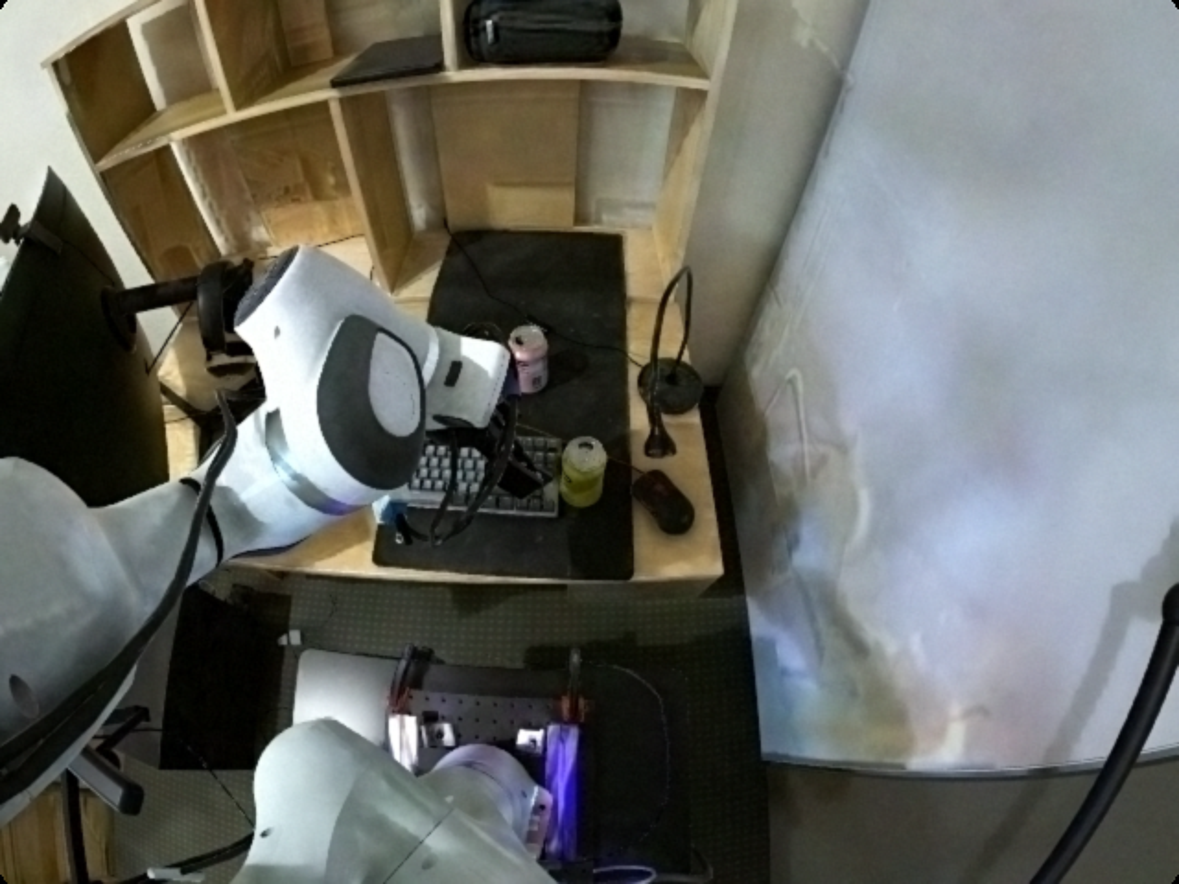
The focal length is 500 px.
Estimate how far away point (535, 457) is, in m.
0.779
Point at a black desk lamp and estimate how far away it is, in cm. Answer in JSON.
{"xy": [673, 395], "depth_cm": 87.9}
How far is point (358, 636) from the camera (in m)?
1.335
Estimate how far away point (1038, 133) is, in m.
0.366
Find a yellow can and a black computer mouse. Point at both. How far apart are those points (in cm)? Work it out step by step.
Yellow can: pixel (588, 453), depth ≈ 69.2 cm
Black computer mouse: pixel (671, 501), depth ≈ 75.5 cm
Offset in the image plane ≈ 14.6 cm
Depth offset = 75.5 - 69.2 = 6.3 cm
Total distance = √(offset in the image plane² + depth offset²) = √(14.6² + 6.3²) = 15.9 cm
